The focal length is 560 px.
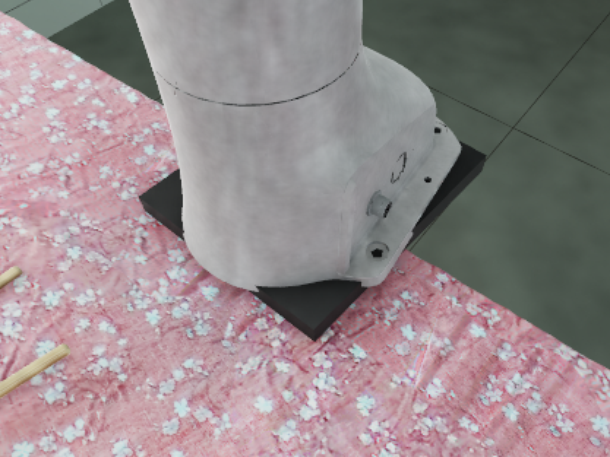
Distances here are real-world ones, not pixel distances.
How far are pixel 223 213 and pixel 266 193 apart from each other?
0.036 m

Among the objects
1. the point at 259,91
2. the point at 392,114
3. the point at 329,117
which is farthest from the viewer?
the point at 392,114

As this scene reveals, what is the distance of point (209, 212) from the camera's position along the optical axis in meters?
0.345

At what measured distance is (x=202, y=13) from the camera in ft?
0.785

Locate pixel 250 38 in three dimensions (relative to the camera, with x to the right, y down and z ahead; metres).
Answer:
(-0.021, -0.078, 0.245)

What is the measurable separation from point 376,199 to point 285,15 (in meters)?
0.147

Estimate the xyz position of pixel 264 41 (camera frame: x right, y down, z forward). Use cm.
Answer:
(-1.6, -7.8, 24.7)

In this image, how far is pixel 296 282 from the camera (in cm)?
36.6

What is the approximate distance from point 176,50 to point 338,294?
17.5 centimetres

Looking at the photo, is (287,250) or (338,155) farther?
(287,250)

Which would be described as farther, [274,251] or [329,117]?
[274,251]

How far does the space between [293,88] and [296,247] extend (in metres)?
0.108

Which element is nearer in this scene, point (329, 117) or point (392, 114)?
point (329, 117)

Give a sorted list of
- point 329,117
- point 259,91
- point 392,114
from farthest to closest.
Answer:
point 392,114 → point 329,117 → point 259,91

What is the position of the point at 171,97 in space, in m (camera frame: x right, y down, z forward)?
(-0.064, -0.064, 0.293)

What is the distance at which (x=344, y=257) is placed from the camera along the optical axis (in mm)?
354

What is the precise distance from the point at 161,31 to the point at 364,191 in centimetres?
14.5

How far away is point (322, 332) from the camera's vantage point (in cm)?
36.0

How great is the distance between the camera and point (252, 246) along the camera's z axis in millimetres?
348

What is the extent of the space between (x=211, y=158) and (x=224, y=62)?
0.211 feet

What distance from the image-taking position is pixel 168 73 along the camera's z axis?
278mm

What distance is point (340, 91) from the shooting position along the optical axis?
0.947ft

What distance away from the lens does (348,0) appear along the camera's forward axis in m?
0.259
